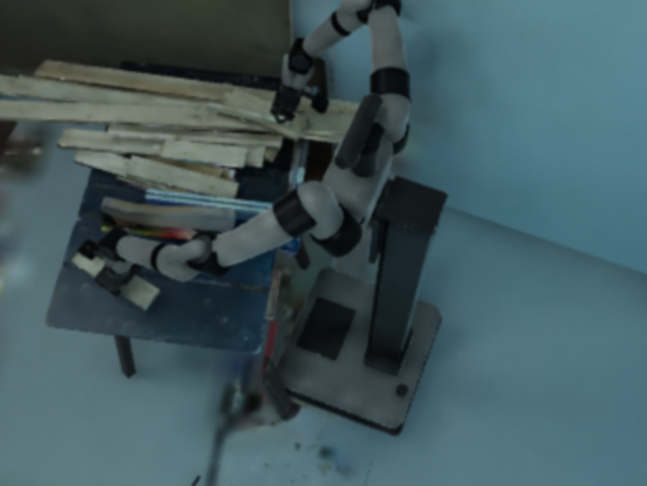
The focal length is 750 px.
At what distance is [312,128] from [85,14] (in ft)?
3.288

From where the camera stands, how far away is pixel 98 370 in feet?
9.163

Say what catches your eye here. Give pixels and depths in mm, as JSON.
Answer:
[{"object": "long wooden board", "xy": [171, 85], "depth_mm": 2365}, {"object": "short pale board", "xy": [183, 150], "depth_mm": 2215}]

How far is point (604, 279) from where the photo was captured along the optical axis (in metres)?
2.929

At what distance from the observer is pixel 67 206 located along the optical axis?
3101 mm

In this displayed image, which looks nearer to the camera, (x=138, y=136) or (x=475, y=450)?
(x=138, y=136)

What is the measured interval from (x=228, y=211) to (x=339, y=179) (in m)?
0.480

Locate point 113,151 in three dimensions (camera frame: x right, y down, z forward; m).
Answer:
(-0.602, -0.261, 2.236)

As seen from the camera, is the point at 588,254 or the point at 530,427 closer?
the point at 530,427

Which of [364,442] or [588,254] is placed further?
[588,254]

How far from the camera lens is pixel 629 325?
9.318 ft

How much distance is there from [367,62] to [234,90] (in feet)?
1.605

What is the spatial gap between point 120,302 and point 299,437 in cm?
92.7

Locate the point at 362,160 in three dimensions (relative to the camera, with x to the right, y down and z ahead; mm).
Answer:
(82, -170, 1560)

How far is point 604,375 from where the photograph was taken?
2.753 metres

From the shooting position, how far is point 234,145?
2.235m

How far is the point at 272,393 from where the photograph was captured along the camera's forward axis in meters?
2.530

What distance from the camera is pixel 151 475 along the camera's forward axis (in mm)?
2621
